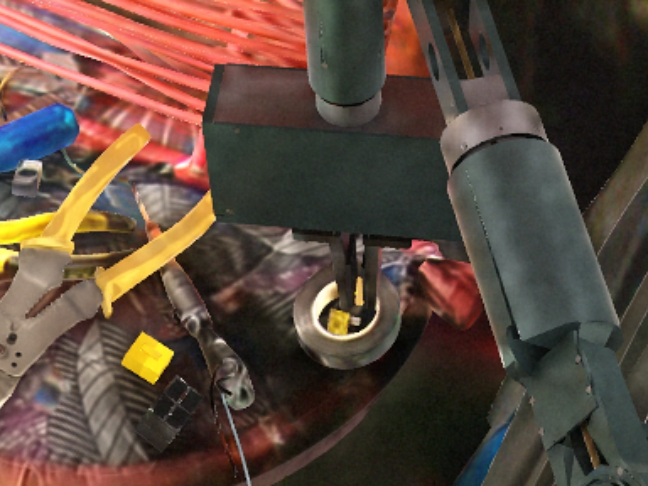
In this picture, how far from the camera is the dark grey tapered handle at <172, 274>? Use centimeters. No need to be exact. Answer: About 138 cm.
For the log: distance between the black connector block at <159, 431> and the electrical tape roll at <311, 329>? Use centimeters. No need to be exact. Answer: About 12 cm.
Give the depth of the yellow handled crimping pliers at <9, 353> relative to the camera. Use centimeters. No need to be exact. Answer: About 132 cm.
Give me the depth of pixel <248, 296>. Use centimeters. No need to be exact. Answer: About 140 cm.
